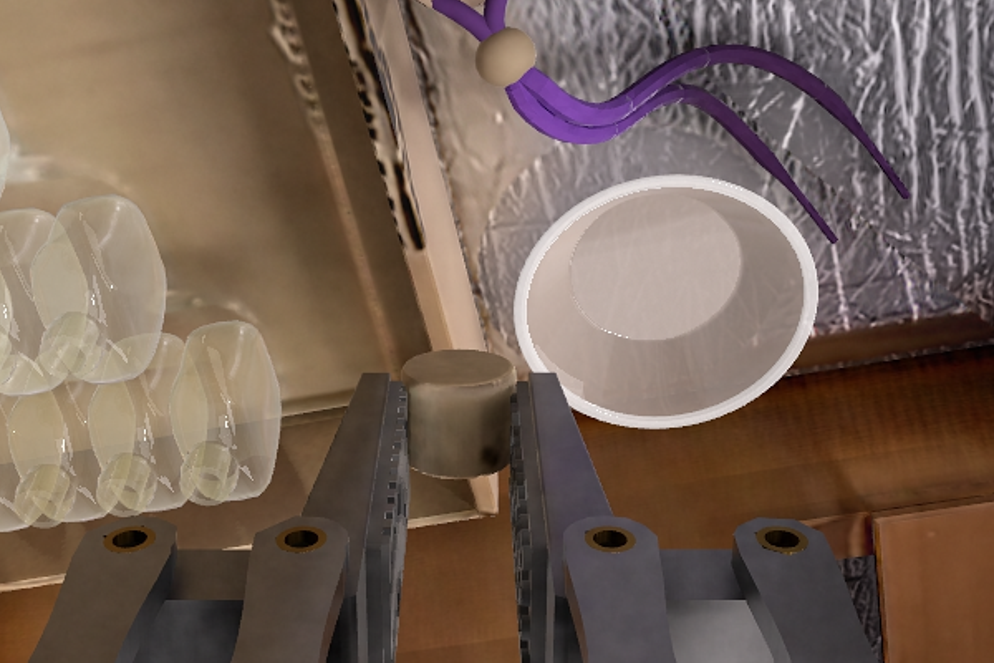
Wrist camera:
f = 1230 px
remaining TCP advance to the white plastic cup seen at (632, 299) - 101 millimeters
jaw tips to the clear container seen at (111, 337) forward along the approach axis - 60 millimeters
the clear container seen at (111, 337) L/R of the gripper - Left
